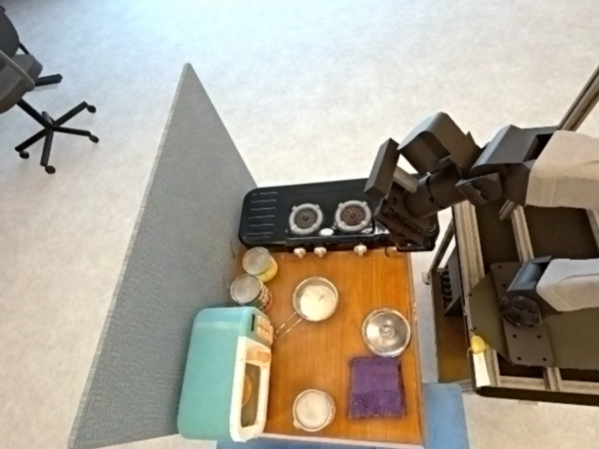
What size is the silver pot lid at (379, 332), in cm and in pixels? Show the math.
True span ≈ 9.9 cm
Endpoints: (361, 332), (411, 332)
Span in the image = 411 - 361 = 50 px
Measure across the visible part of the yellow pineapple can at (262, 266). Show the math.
True span ≈ 8.6 cm
Endpoints: (247, 251), (273, 277)
Span in the image = √((273 - 247)² + (277 - 251)²) = 37 px
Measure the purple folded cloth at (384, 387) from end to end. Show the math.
True span ≈ 10.0 cm
Endpoints: (350, 387), (404, 387)
Span in the image = 404 - 350 = 54 px
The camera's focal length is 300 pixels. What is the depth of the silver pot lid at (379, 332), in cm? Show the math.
Depth = focal length · true span / span in the image = 300 · 9.9 / 50 = 59.4 cm
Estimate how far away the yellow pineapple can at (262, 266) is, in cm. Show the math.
Depth = focal length · true span / span in the image = 300 · 8.6 / 37 = 69.7 cm
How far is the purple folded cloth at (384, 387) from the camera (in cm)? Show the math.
Depth = focal length · true span / span in the image = 300 · 10.0 / 54 = 55.6 cm
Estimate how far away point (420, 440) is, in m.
0.543
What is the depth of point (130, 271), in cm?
43.3
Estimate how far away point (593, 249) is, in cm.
66.1
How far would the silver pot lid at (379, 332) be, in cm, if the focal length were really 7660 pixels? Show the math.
Depth = focal length · true span / span in the image = 7660 · 9.9 / 50 = 1516.7 cm
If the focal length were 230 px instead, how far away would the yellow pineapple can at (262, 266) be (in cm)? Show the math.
Depth = focal length · true span / span in the image = 230 · 8.6 / 37 = 53.5 cm
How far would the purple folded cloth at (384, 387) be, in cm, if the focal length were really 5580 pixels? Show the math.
Depth = focal length · true span / span in the image = 5580 · 10.0 / 54 = 1033.3 cm
